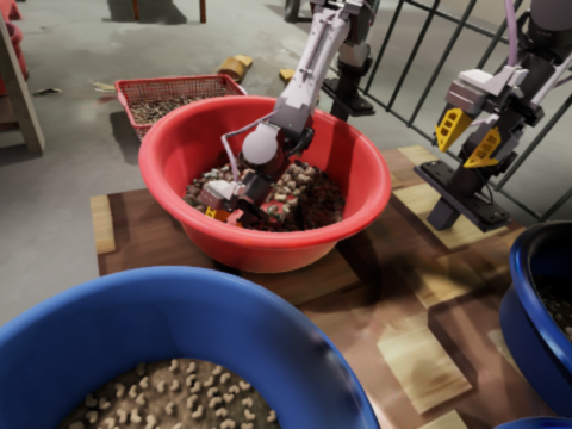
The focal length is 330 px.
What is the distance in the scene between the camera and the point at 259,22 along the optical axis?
5.883 ft

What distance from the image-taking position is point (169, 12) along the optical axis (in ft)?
5.465

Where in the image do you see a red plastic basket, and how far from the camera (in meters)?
[242,91], 0.967 meters

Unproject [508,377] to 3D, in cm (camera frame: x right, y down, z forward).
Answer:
(36.1, 26.4, 54.5)

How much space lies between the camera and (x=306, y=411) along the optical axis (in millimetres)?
377

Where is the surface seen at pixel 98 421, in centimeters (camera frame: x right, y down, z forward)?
(-22.6, 24.8, 39.3)

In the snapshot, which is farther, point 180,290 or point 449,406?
point 449,406

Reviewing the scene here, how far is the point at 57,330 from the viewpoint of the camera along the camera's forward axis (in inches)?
13.60

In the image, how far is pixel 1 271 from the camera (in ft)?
1.735

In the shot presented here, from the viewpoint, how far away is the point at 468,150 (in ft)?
2.073

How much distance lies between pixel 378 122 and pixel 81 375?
107.0 centimetres

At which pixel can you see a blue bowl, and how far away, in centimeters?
[20,377], 32.8 centimeters

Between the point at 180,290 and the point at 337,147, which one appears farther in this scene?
the point at 337,147

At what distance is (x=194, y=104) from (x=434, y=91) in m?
1.166

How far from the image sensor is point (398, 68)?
159.5 centimetres

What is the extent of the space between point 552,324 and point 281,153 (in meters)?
0.453

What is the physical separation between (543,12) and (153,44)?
53.52 inches

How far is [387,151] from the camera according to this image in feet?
3.298

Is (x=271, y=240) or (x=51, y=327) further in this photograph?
(x=271, y=240)

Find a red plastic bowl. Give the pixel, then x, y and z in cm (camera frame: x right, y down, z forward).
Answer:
(185, 145), at (-21.3, -14.5, 69.4)
